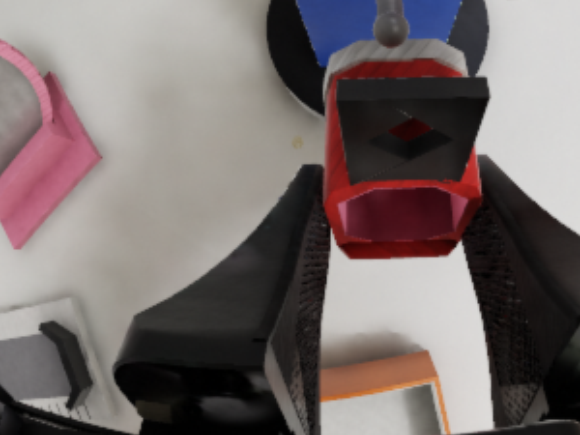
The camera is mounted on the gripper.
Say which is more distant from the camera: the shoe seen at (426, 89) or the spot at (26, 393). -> The spot at (26, 393), by depth.
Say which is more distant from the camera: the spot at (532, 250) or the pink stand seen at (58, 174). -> The pink stand seen at (58, 174), by depth.
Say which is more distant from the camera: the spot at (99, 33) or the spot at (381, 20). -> The spot at (99, 33), by depth.
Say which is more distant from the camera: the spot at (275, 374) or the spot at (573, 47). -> The spot at (573, 47), by depth.
